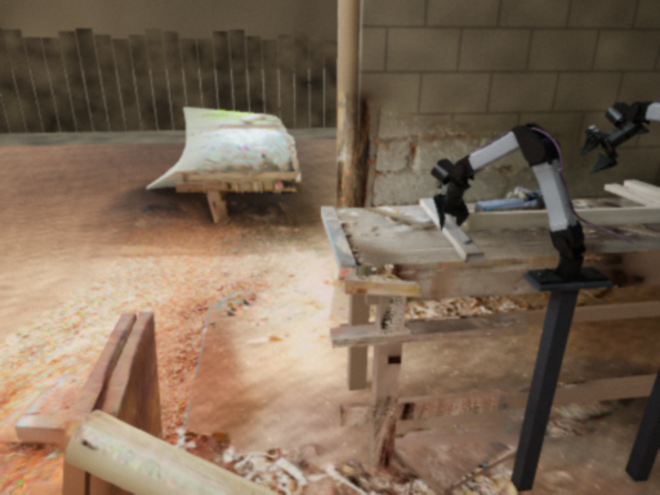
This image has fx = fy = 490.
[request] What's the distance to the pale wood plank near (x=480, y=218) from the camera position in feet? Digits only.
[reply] 5.8
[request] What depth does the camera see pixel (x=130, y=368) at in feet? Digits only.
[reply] 4.2
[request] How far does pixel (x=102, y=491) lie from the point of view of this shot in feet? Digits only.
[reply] 3.5
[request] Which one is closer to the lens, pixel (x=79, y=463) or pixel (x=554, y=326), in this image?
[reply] pixel (x=79, y=463)
